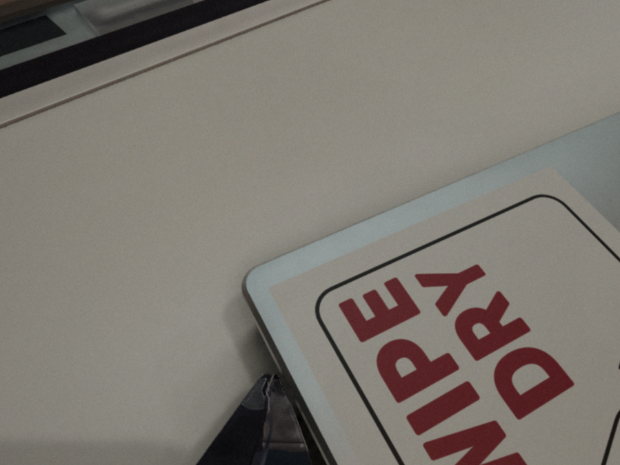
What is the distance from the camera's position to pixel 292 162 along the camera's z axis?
163 mm

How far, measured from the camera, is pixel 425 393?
0.321 feet

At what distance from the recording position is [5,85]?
18.0 centimetres

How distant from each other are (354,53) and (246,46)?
4.4 cm

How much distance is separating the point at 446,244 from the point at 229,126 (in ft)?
0.299

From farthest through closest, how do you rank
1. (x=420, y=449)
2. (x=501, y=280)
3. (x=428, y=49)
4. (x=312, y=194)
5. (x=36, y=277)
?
1. (x=428, y=49)
2. (x=312, y=194)
3. (x=36, y=277)
4. (x=501, y=280)
5. (x=420, y=449)

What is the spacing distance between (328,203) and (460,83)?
84 millimetres

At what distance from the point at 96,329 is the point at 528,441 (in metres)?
0.106

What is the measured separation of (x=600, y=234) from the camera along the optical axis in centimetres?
12.3

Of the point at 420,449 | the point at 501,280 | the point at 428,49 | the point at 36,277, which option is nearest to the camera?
the point at 420,449

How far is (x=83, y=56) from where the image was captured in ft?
0.629

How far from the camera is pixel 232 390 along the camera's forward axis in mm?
118

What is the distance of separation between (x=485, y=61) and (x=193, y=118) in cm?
12.3

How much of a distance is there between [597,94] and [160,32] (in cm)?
18.2

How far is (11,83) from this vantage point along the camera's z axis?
0.593 feet

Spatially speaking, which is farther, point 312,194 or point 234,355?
point 312,194

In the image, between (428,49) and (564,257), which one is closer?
(564,257)

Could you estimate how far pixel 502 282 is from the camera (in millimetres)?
114

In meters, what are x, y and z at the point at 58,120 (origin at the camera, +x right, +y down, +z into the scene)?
(-0.087, -0.039, 0.169)

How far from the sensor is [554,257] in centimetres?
11.8

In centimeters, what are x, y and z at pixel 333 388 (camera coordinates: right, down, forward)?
(0.5, 3.2, 9.8)

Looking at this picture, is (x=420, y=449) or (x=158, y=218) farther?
(x=158, y=218)

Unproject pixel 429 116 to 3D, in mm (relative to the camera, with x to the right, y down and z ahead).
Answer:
(45, -44, 180)
